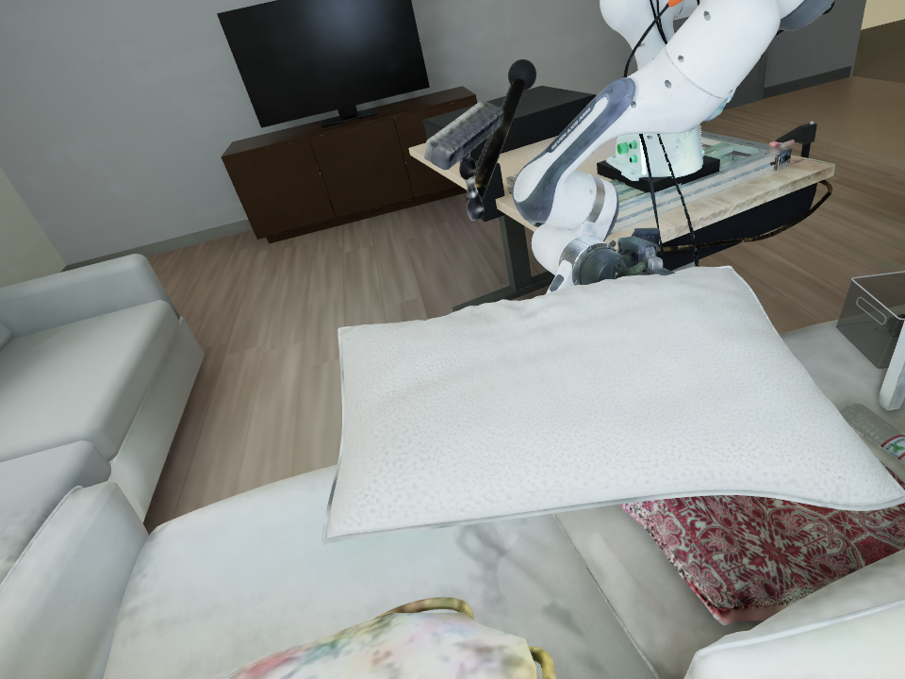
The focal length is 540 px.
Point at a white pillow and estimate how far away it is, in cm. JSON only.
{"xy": [657, 427], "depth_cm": 51.5}
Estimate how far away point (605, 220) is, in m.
0.90
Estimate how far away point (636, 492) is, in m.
0.50
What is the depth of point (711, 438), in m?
0.51
